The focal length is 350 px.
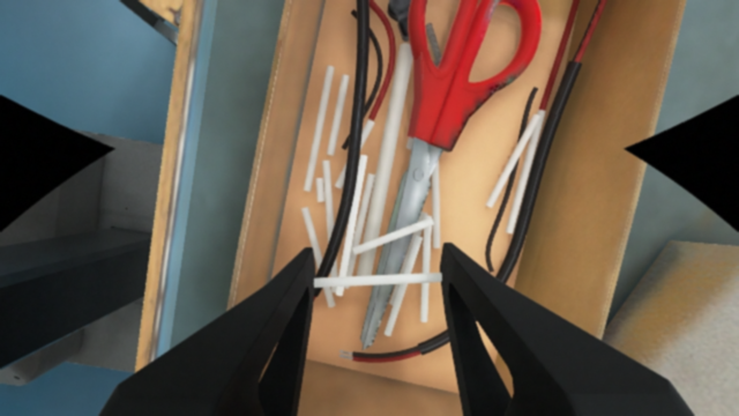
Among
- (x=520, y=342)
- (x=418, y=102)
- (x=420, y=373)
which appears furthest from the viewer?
(x=420, y=373)

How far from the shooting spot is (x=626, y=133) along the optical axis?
125 mm

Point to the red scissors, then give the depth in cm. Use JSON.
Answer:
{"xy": [435, 95], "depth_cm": 15.4}

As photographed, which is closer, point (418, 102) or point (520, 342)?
point (520, 342)

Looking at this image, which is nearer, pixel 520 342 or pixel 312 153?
pixel 520 342

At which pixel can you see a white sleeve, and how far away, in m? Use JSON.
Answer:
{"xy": [529, 160], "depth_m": 0.168}

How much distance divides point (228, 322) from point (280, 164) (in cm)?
8.1

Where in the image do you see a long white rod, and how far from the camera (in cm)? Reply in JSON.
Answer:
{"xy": [386, 158], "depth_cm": 16.3}

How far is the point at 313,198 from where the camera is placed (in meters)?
0.171

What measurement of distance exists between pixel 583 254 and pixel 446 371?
9.1 centimetres

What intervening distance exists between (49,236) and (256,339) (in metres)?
0.782

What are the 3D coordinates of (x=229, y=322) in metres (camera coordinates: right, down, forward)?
(-0.031, 0.025, 0.077)

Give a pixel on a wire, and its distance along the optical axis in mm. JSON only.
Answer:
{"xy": [370, 103], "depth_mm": 166}

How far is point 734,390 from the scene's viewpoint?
122 mm

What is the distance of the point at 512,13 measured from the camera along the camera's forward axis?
16.6cm

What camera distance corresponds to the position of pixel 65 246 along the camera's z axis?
1.803 ft

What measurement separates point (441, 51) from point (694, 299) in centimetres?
15.9

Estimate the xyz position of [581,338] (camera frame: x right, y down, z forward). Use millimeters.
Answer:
(41, 25, 67)

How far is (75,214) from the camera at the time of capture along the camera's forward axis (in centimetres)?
66.9

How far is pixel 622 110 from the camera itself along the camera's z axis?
0.422 feet

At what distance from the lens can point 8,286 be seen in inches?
16.00
